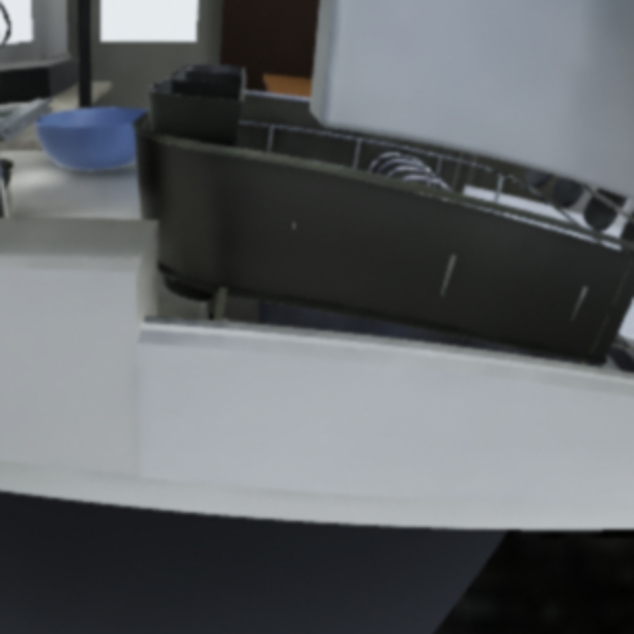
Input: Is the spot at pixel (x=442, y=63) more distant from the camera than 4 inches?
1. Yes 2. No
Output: 1. Yes
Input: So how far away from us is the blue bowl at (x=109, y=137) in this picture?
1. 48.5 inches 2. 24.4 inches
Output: 2. 24.4 inches
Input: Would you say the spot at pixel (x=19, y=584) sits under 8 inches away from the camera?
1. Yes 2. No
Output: 2. No
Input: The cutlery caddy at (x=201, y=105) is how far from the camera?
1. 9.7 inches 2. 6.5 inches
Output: 1. 9.7 inches
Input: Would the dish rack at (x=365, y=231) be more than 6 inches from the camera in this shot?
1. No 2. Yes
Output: 2. Yes
